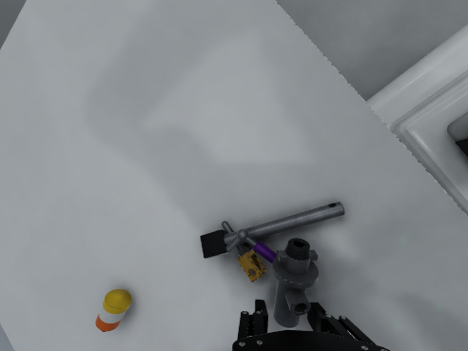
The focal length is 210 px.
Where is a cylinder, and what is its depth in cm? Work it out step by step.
Location: (292, 291)
Edges: (277, 282), (315, 282)
Apparent size = 315 − 277 = 38 px
Real size ≈ 3.0 cm
Distance = focal length × real size / apparent size = 210 × 3.0 / 38 = 16.6 cm
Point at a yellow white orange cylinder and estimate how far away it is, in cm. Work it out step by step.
Location: (111, 318)
Edges: (102, 305), (123, 315)
Apparent size = √((123 − 102)² + (315 − 305)²) = 23 px
Real size ≈ 2.7 cm
Distance = focal length × real size / apparent size = 210 × 2.7 / 23 = 24.7 cm
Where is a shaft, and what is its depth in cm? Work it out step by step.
Location: (303, 221)
Edges: (249, 235), (343, 207)
Apparent size = √((343 − 249)² + (235 − 207)²) = 98 px
Real size ≈ 8.1 cm
Distance = focal length × real size / apparent size = 210 × 8.1 / 98 = 17.4 cm
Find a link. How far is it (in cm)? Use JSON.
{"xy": [263, 249], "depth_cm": 18.1}
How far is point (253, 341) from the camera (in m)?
0.121
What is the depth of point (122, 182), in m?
0.249
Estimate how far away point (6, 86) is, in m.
0.297
